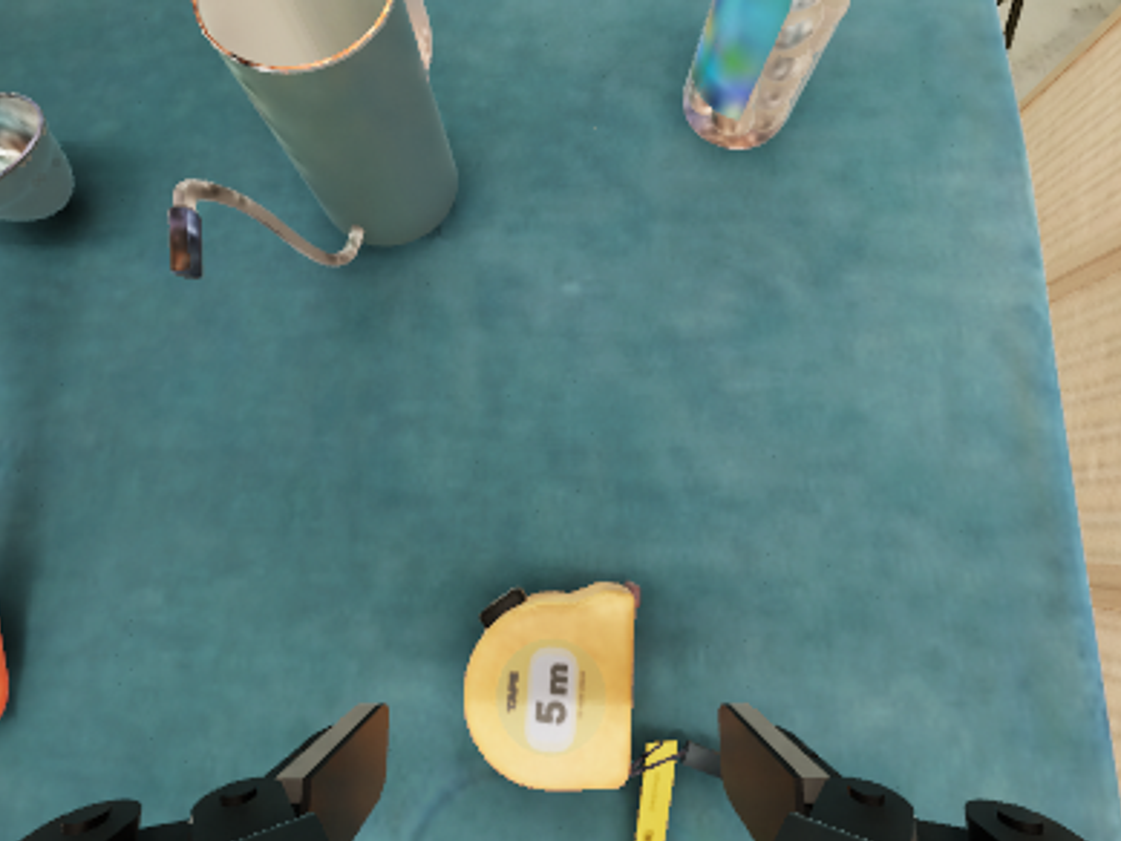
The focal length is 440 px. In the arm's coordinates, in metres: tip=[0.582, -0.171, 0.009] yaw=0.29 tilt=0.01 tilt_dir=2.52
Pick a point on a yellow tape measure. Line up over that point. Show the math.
Yellow tape measure: pixel (583, 652)
Spot straight below the gripper: (554, 693)
Offset right in the image ≈ 0.010 m
Offset up in the image ≈ 0.013 m
Image right, in the arm's axes = (cos(yaw), sin(yaw)) = (cos(0.29), sin(0.29)) = (0.958, 0.286)
Image up, in the arm's axes = (-sin(yaw), cos(yaw)) = (-0.286, 0.958)
Move = offset right × image right + offset up × image up = 0.010 × (0.958, 0.286) + 0.013 × (-0.286, 0.958) = (0.006, 0.015) m
Goal = tip + move = (0.582, -0.171) + (0.006, 0.015) = (0.588, -0.156) m
Length of the move = √(0.006² + 0.015²) = 0.016 m
Already lined up (within 0.02 m)? 0.016 < 0.02, so yes
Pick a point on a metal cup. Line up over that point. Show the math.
Metal cup: pixel (306, 56)
Spot straight below the gripper: (554, 693)
Offset right in the image ≈ -0.101 m
Offset up in the image ≈ 0.245 m
Image right, in the arm's axes = (cos(yaw), sin(yaw)) = (cos(0.29), sin(0.29)) = (0.958, 0.286)
Image up, in the arm's axes = (-sin(yaw), cos(yaw)) = (-0.286, 0.958)
Move = offset right × image right + offset up × image up = -0.101 × (0.958, 0.286) + 0.245 × (-0.286, 0.958) = (-0.167, 0.206) m
Goal = tip + move = (0.582, -0.171) + (-0.167, 0.206) = (0.415, 0.035) m
Length of the move = √((-0.167)² + 0.206²) = 0.265 m
Already lined up (within 0.02 m)? 0.265 ≥ 0.02, so no
